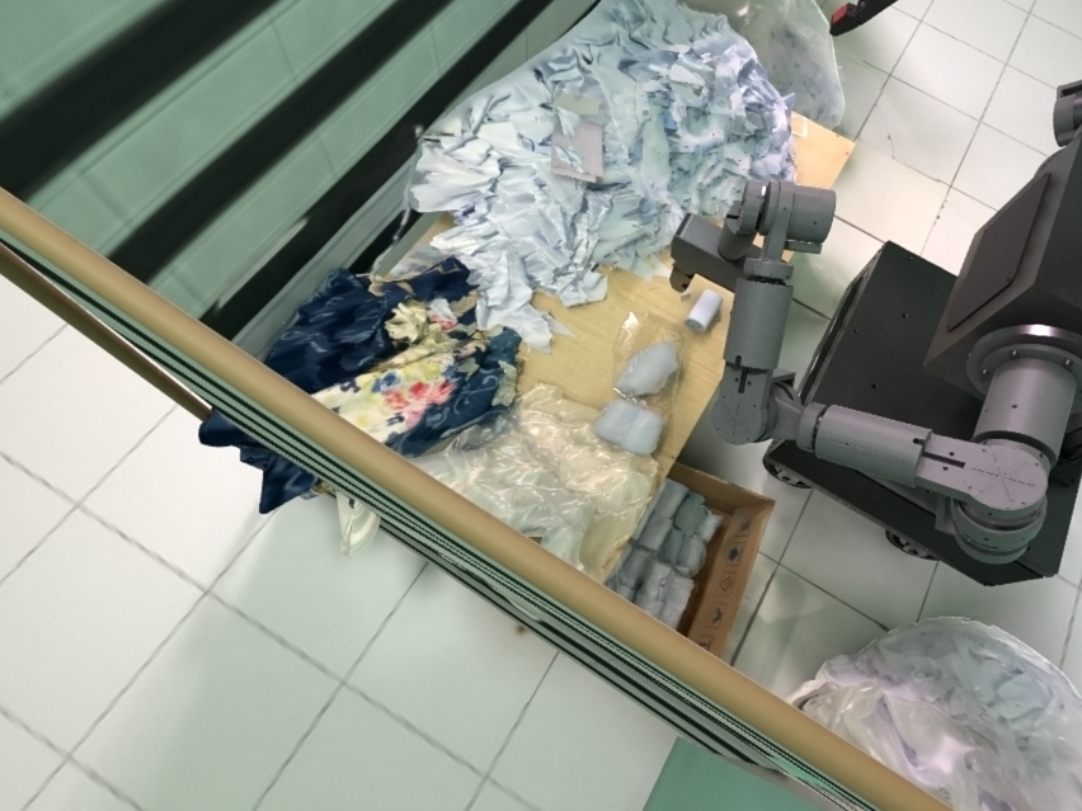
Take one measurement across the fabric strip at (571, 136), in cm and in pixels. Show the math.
Real size ≈ 9.7 cm
Edges: (552, 136), (601, 137)
Apparent size = √((601 − 552)² + (137 − 136)²) = 49 px
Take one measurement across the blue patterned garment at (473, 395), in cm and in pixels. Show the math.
Real size ≈ 27.5 cm
Edges: (416, 458), (519, 347)
Apparent size = √((519 − 416)² + (458 − 347)²) = 151 px
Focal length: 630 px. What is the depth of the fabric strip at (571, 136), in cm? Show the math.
Distance from the camera = focal length × real size ÷ apparent size = 630 × 9.7 ÷ 49 = 124.7 cm
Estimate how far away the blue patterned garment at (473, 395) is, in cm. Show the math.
Distance from the camera = focal length × real size ÷ apparent size = 630 × 27.5 ÷ 151 = 114.7 cm
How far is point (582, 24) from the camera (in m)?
1.289
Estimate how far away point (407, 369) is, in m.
1.092
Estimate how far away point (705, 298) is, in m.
1.272
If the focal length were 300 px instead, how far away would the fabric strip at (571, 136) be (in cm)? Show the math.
Distance from the camera = focal length × real size ÷ apparent size = 300 × 9.7 ÷ 49 = 59.4 cm
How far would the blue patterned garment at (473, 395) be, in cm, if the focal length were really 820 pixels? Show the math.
Distance from the camera = focal length × real size ÷ apparent size = 820 × 27.5 ÷ 151 = 149.3 cm
